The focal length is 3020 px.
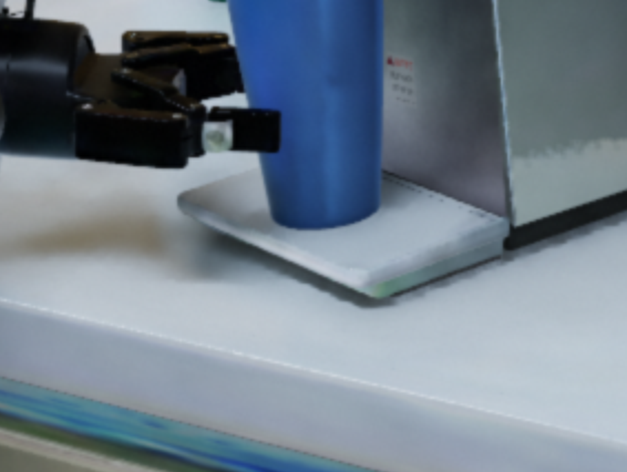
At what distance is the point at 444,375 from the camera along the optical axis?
4.743ft

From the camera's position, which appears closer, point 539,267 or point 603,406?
point 603,406

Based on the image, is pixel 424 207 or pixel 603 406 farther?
pixel 424 207

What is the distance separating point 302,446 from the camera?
1491 millimetres

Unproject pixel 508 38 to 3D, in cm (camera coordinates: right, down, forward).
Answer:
(9.9, -10.1, 153.6)

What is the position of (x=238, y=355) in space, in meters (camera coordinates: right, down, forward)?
(-0.037, 0.059, 1.499)

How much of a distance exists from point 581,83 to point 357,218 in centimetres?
13.7

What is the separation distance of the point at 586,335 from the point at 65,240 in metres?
0.34

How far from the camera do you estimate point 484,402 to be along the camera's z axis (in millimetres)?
1412

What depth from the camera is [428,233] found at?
1.56 m

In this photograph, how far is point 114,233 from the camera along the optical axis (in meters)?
1.68

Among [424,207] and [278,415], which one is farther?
[424,207]

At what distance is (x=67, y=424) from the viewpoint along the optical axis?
5.434 feet

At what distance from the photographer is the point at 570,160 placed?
5.183 ft

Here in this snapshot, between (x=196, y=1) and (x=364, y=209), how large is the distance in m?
0.54

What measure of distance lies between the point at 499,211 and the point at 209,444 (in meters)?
0.20

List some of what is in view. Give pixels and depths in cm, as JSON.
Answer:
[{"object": "blue cup", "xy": [297, 1], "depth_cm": 152.7}, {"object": "tray", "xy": [481, 240], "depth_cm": 156.0}]

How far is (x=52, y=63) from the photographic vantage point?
5.147 feet
